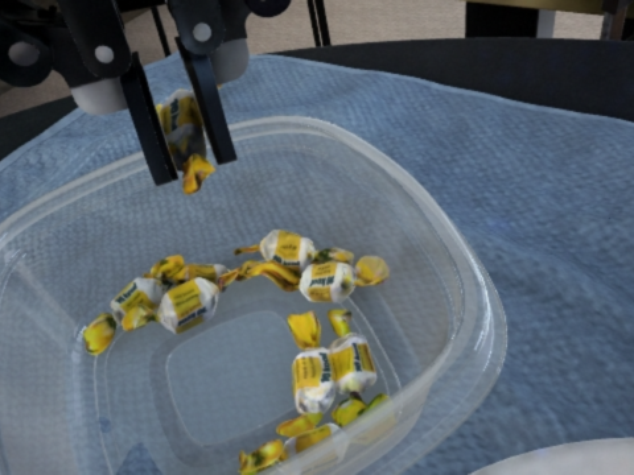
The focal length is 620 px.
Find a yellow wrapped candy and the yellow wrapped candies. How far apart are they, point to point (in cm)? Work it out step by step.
Yellow wrapped candy: pixel (333, 277), depth ≈ 25.6 cm
Yellow wrapped candies: pixel (271, 246), depth ≈ 28.0 cm
Difference across the image ≈ 3.0 cm
Depth difference = 28.0 - 25.6 = 2.4 cm
Distance = √(difference across the image² + depth difference²) = √(3.0² + 2.4²) = 3.8 cm
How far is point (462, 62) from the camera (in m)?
0.40
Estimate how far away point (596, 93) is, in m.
0.35
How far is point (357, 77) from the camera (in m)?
0.40
